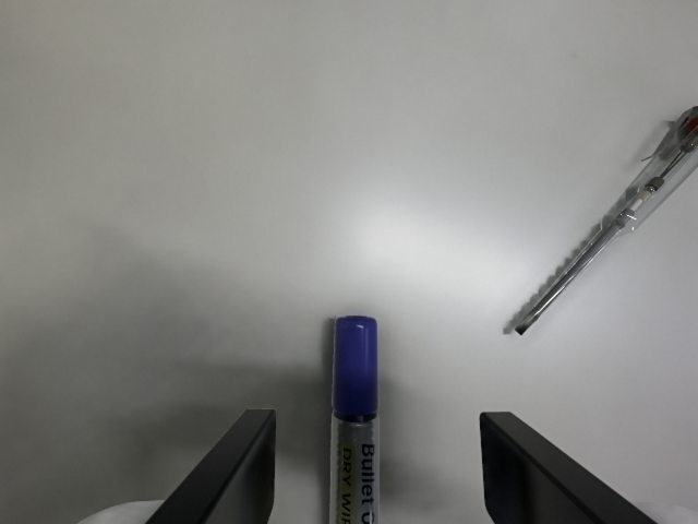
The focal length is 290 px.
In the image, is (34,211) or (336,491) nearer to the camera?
(336,491)

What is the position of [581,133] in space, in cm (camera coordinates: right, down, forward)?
(11.3, -6.2, 14.0)

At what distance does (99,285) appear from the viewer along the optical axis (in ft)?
0.435

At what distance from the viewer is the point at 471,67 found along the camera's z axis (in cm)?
14.4

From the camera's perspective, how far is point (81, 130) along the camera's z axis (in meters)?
0.142

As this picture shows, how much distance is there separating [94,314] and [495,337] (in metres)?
0.181

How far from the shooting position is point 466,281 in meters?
0.132

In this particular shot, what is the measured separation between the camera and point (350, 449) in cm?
10.6

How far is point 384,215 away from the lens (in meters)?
0.136

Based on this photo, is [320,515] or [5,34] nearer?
[320,515]

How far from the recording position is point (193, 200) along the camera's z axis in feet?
0.450

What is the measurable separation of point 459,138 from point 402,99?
0.034 meters

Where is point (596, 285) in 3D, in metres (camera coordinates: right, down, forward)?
(0.112, 0.011, 0.131)

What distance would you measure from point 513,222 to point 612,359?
7.4 cm

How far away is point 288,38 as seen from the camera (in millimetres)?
147

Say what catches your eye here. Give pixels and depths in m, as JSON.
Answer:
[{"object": "small clear screwdriver", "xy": [658, 186], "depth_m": 0.122}]

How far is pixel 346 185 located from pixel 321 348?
0.077 meters
